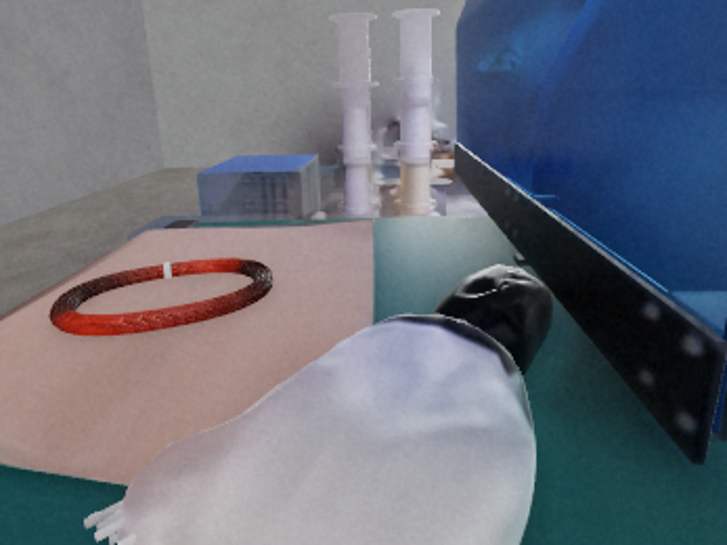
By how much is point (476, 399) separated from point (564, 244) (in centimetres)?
15.6

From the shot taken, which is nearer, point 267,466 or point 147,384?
point 267,466

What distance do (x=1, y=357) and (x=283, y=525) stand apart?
0.24 m

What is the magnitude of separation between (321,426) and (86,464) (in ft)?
0.38

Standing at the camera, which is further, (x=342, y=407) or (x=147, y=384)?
(x=147, y=384)

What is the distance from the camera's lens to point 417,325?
0.591ft

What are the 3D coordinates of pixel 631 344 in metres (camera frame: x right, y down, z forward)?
(0.116, 0.029, 0.210)

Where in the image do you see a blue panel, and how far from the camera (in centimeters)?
(640, 11), 18.6 centimeters

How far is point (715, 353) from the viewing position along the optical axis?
15.8 cm

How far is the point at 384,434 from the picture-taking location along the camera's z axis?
14.5 cm

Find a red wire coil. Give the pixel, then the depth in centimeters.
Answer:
(78, 296), 33.5 centimeters

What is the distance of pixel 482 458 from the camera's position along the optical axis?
154 millimetres

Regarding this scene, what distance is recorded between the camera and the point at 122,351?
0.28 m

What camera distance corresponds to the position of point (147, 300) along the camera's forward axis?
0.34 metres

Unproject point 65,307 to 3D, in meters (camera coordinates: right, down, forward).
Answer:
(-0.196, 0.019, 0.314)

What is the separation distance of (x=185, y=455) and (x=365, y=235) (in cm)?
34.1

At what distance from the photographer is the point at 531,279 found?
0.29 meters

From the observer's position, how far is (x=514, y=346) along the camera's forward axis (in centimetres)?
24.3

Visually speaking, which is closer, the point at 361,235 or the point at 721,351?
the point at 721,351
